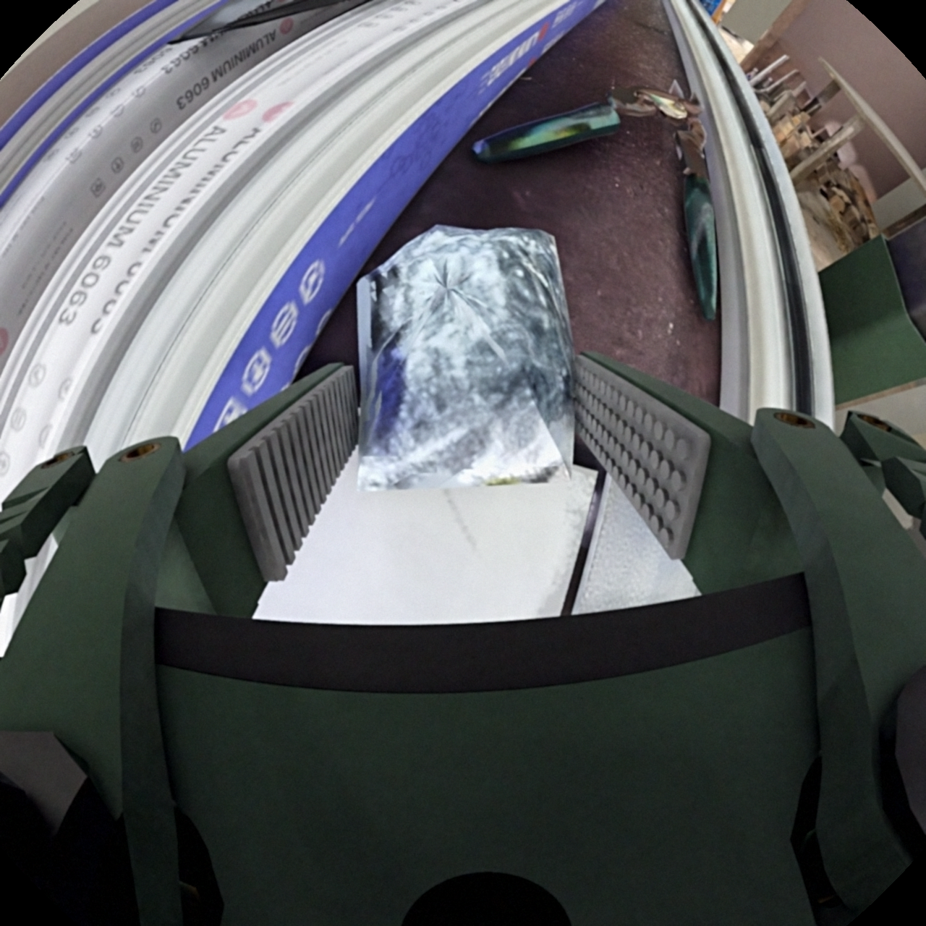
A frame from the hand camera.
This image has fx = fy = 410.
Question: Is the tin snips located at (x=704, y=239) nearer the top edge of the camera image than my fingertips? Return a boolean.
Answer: true

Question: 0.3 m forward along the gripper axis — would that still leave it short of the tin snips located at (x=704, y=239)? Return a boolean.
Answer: false

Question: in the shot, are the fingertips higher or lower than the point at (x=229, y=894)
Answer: higher

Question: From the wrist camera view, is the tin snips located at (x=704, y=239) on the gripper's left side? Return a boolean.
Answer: false

